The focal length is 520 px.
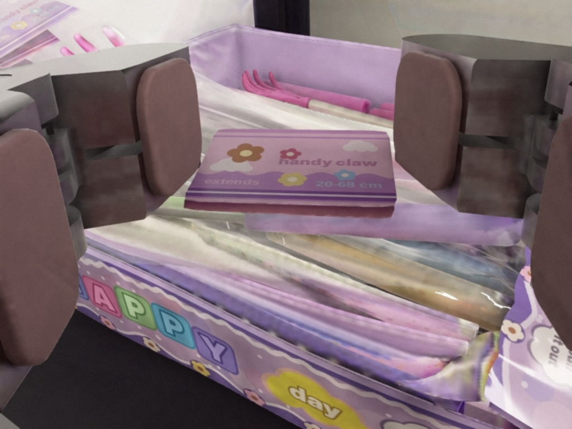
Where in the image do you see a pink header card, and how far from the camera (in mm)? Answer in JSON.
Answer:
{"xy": [306, 174], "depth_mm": 142}

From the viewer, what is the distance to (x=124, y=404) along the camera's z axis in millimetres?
211

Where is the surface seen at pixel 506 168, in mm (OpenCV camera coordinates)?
(46, -9, 108)

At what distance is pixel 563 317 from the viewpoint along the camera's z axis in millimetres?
71

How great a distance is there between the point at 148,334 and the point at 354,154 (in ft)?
0.402

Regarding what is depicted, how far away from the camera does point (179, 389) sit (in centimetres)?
21.6

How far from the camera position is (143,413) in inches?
8.17

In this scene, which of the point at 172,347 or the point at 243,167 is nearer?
the point at 243,167

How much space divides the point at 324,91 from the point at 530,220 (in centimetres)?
34.1

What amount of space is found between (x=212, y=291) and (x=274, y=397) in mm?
45

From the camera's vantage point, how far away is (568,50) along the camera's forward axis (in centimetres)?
10.8

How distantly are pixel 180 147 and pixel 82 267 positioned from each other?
11.8 cm

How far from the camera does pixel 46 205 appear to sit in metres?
0.073

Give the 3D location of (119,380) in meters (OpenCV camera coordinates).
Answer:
(-0.071, 0.070, 0.221)

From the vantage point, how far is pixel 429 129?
0.118 m

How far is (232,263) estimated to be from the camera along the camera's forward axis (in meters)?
0.175

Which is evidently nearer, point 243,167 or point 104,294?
point 243,167
